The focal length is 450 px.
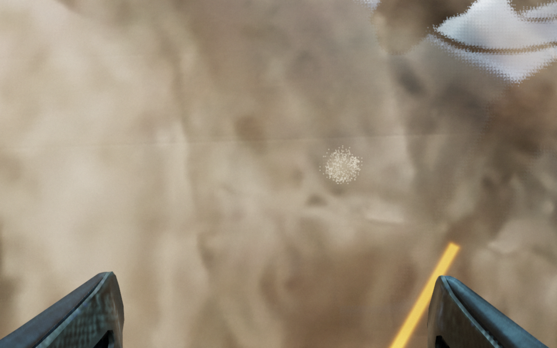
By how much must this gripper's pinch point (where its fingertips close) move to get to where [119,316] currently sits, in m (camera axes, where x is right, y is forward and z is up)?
(-0.034, 0.001, -0.004)

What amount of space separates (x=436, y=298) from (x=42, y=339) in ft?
0.25

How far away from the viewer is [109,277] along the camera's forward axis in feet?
0.31

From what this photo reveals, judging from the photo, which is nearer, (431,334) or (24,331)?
(24,331)

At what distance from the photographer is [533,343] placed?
7.1 cm

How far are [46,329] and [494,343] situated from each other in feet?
0.23

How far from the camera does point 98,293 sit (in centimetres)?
8.7

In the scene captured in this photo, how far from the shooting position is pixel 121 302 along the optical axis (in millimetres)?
102

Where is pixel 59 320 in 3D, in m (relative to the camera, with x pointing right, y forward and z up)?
(-0.037, 0.076, -0.025)

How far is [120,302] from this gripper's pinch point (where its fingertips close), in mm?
34

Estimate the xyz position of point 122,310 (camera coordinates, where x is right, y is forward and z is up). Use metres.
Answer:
(-0.035, 0.103, -0.031)

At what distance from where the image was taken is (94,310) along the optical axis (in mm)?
85

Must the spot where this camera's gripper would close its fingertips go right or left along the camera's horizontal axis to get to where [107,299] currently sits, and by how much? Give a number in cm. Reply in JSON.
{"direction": "left", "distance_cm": 3.3}

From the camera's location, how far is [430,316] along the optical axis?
101 millimetres

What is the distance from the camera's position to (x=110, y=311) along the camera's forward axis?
0.300 ft

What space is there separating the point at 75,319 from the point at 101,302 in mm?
11

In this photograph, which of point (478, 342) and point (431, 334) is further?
point (431, 334)

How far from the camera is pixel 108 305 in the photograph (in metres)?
0.09

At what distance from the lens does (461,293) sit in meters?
0.09

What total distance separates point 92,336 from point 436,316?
67mm

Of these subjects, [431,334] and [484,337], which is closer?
[484,337]

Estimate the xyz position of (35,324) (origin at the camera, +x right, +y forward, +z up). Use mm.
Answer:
(-40, 75, -25)
